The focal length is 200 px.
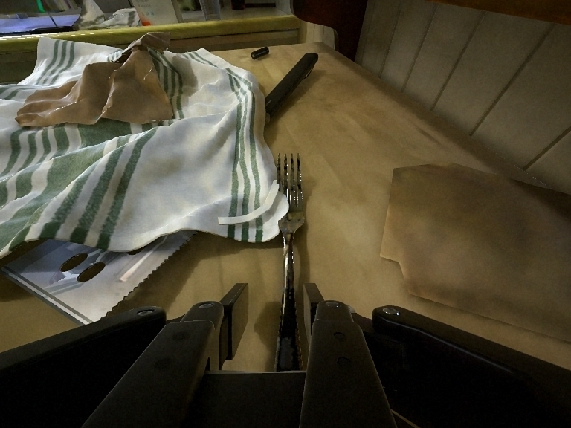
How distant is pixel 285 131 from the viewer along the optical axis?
26.3 cm

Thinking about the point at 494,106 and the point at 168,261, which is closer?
the point at 168,261

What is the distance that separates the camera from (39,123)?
0.775 ft

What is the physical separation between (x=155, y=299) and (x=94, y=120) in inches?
9.77

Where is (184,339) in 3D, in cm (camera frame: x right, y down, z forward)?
(-2.1, 2.6, 4.2)

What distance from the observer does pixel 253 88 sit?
26.1 cm

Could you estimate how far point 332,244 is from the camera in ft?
0.519

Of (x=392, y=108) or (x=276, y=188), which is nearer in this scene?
(x=276, y=188)

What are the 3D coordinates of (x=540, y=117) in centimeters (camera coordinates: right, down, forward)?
(28.6, -10.8, 22.8)

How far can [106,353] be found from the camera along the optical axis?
0.061m

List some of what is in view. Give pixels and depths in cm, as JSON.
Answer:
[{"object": "brown paper", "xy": [99, 93], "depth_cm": 25.9}, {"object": "brown napkin", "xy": [496, 248], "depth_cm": 15.0}, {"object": "metal fork", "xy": [288, 323], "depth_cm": 11.5}]

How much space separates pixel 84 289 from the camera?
0.116 m

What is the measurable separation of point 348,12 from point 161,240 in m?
0.587

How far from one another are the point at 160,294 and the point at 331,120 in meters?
0.275

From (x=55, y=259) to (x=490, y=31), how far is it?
0.493 m

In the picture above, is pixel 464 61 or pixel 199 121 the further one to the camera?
pixel 464 61

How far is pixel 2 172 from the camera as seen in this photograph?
213mm

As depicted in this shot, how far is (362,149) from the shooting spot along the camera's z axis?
9.26 inches
